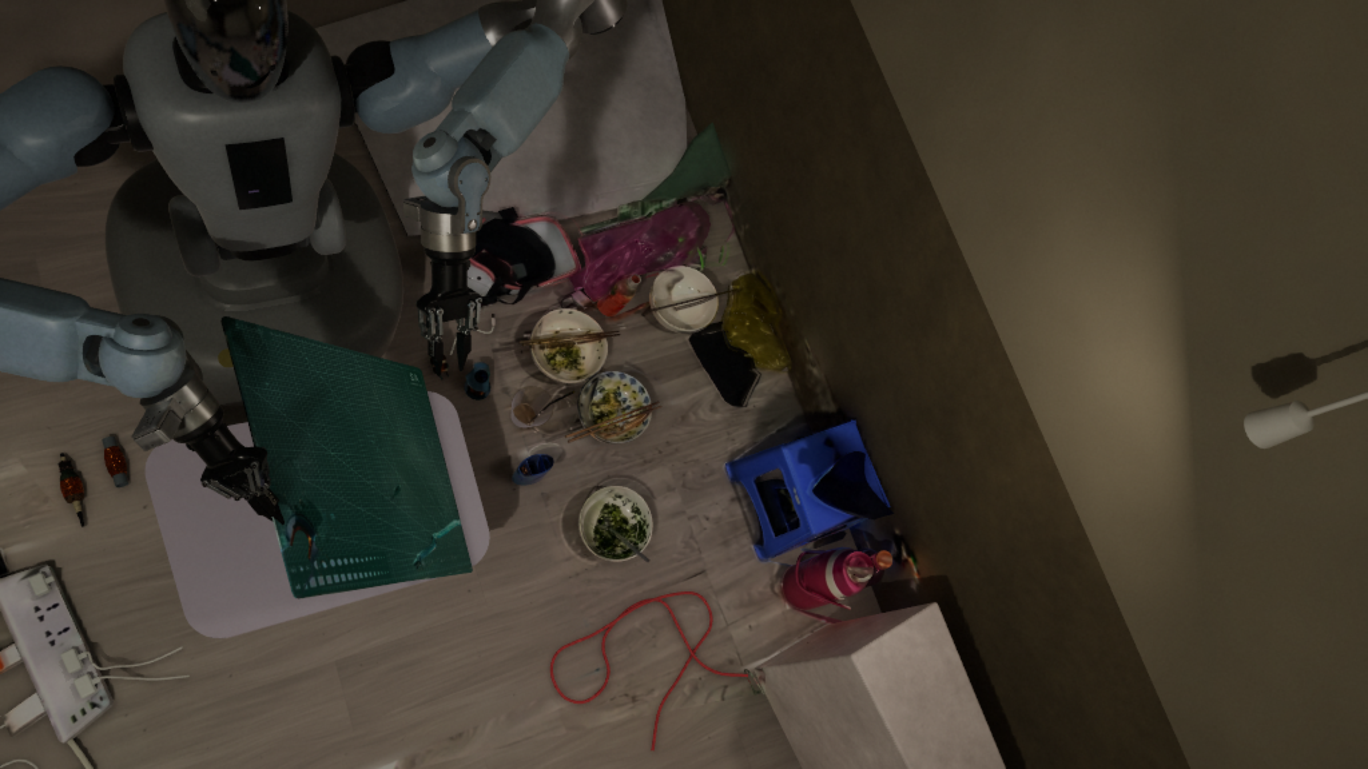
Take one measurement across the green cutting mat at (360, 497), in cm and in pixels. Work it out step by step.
Actual span: about 42.9 cm
Endpoints: (320, 341), (383, 584)
Apparent span = sqrt((383 - 320)^2 + (584 - 341)^2) = 251 px
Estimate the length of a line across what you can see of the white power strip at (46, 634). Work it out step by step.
Actual span: about 33.2 cm
Endpoints: (19, 572), (88, 726)
Apparent span = sqrt((88 - 19)^2 + (726 - 572)^2) = 169 px
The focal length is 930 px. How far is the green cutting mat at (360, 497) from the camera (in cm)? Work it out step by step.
Distance = focal length * actual span / apparent span = 930 * 42.9 / 251 = 159.0 cm
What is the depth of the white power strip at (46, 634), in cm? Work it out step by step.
Distance = focal length * actual span / apparent span = 930 * 33.2 / 169 = 182.7 cm
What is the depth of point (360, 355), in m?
1.719
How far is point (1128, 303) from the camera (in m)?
1.572
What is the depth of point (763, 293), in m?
2.558
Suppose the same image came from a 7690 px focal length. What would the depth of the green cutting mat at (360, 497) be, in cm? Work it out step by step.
Distance = focal length * actual span / apparent span = 7690 * 42.9 / 251 = 1314.3 cm
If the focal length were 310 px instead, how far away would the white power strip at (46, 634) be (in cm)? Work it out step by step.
Distance = focal length * actual span / apparent span = 310 * 33.2 / 169 = 60.9 cm
